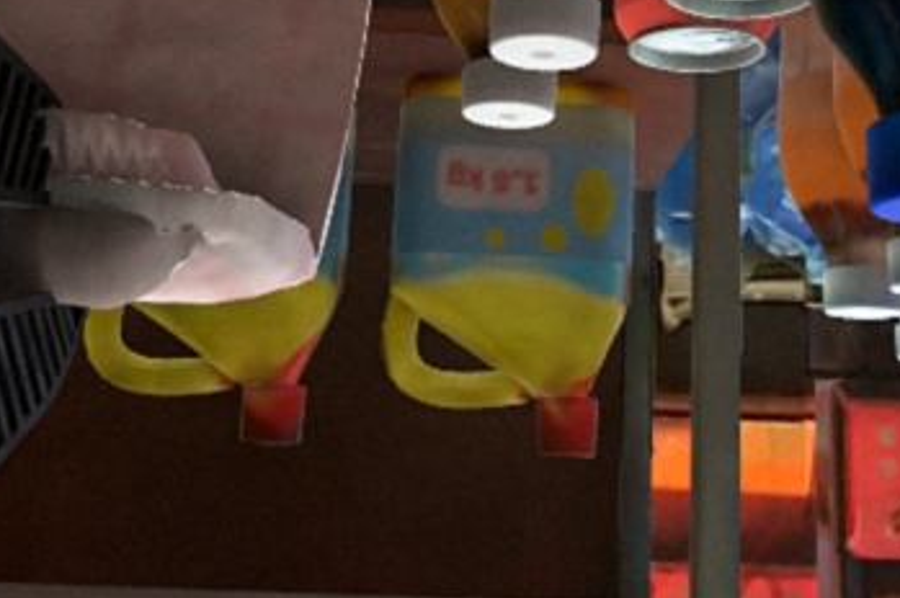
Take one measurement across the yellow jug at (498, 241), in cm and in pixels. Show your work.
Physical size ≈ 15.1 cm
Edges: (392, 236), (631, 249)
Size in the image = √((631 − 392)² + (249 − 236)²) = 239 px
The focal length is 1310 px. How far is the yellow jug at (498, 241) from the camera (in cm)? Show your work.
Distance = focal length × physical size ÷ size in the image = 1310 × 15.1 ÷ 239 = 82.8 cm
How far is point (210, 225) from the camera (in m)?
0.17
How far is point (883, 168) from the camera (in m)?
0.23
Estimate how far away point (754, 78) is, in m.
1.45
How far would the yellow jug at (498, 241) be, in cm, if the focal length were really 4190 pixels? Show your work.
Distance = focal length × physical size ÷ size in the image = 4190 × 15.1 ÷ 239 = 264.7 cm
